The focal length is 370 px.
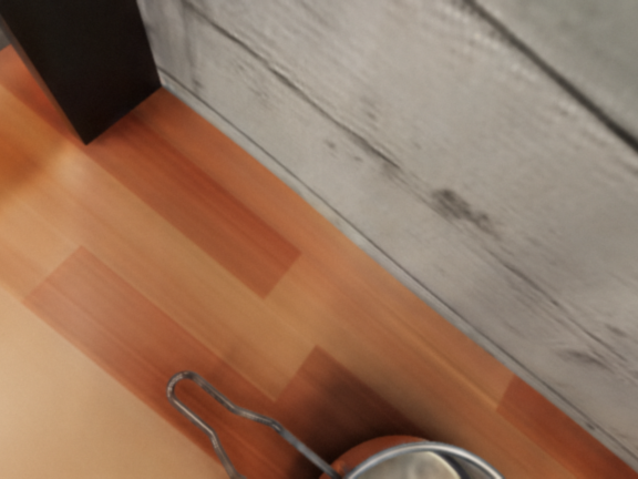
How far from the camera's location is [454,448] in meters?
0.14

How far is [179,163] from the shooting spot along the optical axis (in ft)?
0.55

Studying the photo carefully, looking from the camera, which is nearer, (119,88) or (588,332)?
(588,332)

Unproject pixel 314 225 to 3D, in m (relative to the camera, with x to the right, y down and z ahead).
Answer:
(-0.002, -0.007, 0.175)

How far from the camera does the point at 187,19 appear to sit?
120 mm

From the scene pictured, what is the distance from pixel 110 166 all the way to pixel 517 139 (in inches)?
6.18

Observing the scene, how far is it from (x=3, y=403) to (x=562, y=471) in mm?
238

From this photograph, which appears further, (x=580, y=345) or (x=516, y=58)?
(x=580, y=345)

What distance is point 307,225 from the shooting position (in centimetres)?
17.4

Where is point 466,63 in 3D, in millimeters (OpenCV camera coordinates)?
(29, -34, 73)

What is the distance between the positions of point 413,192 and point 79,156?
0.14 m

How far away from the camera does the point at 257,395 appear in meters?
0.15

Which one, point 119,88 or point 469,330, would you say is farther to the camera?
point 469,330

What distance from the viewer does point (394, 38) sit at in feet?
0.26

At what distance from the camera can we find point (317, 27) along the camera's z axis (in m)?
0.09

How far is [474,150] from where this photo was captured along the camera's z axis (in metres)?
0.09

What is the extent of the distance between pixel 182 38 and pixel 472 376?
0.616ft
